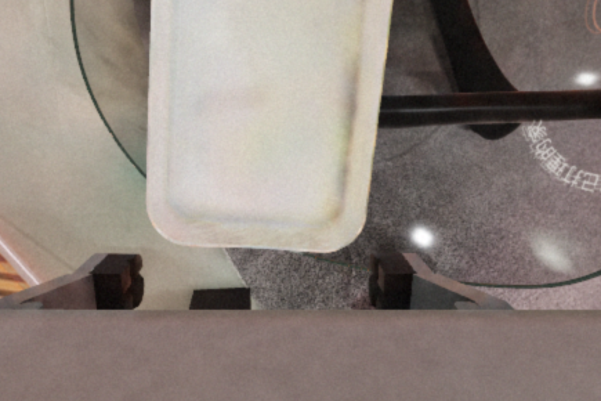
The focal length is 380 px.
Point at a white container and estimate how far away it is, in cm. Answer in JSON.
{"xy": [308, 58], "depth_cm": 47.7}
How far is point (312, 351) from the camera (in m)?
0.07
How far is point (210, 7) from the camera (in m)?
0.46
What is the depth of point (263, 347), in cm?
6.6
